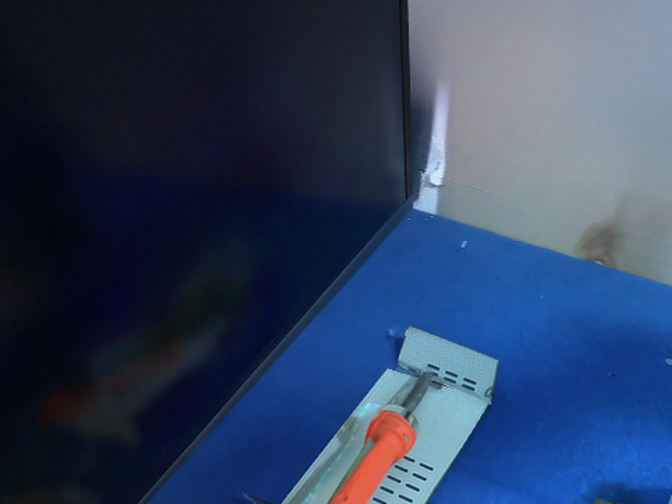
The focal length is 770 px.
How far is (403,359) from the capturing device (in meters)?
0.588

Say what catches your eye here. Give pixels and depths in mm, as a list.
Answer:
- orange soldering iron [357, 485]: 457 mm

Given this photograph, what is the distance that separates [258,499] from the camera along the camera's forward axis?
0.485 m

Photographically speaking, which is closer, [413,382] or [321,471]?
[321,471]

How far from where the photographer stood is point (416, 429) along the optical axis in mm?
510

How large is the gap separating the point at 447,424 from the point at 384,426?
64 mm

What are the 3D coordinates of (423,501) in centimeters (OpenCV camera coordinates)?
(5.6, 16.0, 49.0)

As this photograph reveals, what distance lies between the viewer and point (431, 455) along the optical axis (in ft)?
1.704

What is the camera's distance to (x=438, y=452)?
0.521m

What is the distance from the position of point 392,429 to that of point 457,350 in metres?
0.105

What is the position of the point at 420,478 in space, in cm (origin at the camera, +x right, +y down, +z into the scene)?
(5.6, 14.9, 50.5)

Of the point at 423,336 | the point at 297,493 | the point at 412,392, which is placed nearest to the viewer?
the point at 297,493

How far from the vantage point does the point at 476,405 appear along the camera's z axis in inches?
21.85

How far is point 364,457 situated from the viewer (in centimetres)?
47.8

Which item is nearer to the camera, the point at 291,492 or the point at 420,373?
the point at 291,492

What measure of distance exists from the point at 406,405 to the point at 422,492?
65 mm

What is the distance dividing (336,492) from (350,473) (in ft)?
0.053

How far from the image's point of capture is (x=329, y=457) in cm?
52.0
